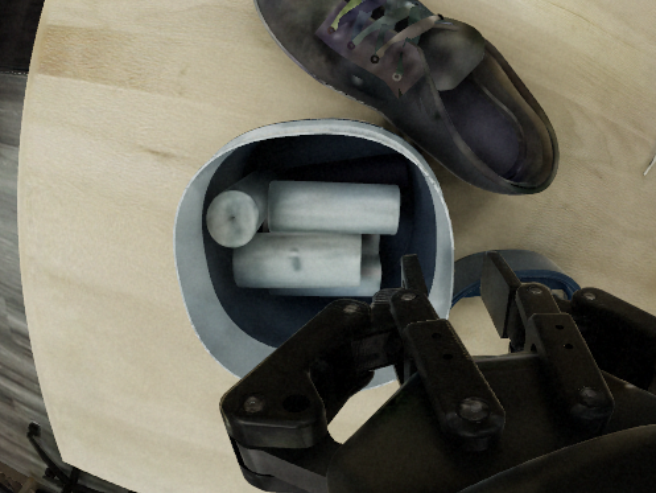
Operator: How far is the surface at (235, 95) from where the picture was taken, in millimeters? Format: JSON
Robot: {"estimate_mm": 267}
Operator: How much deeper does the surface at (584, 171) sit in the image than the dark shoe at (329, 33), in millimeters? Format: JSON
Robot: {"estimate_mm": 61}
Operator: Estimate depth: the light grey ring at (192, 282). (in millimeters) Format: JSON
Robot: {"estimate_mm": 194}
